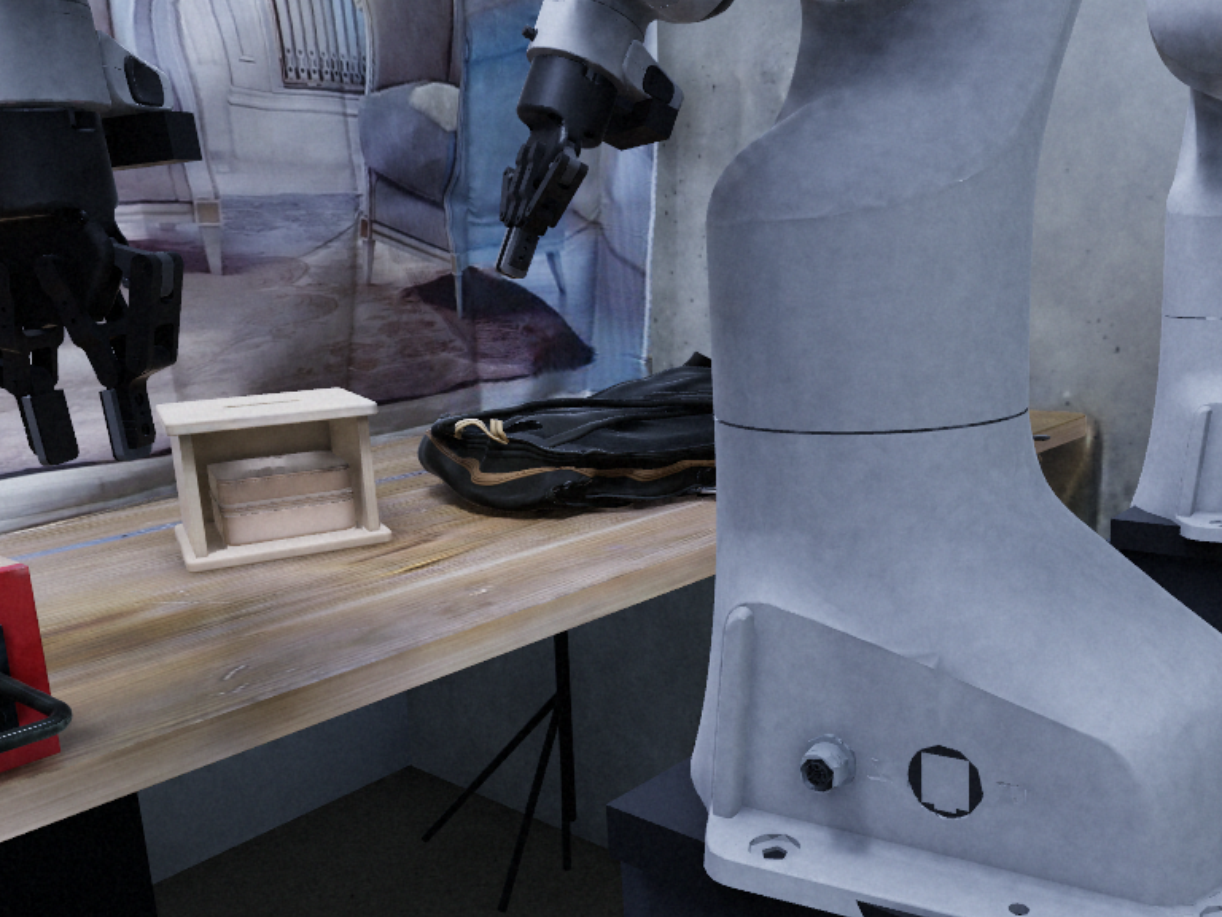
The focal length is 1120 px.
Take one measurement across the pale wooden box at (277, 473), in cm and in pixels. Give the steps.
Physical span ≈ 14.2 cm
Edge pixels: (178, 488), (372, 459)
Span in the image = √((372 − 178)² + (488 − 459)²) = 196 px
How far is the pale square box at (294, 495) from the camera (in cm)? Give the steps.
Physical span ≈ 10.3 cm
Edge pixels: (213, 506), (352, 488)
Span in the image = √((352 − 213)² + (506 − 488)²) = 140 px
Distance = focal length × physical span / span in the image = 1120 × 10.3 / 140 = 82.4 cm
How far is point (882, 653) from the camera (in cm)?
34.1
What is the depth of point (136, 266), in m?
0.539
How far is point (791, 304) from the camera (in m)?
0.347
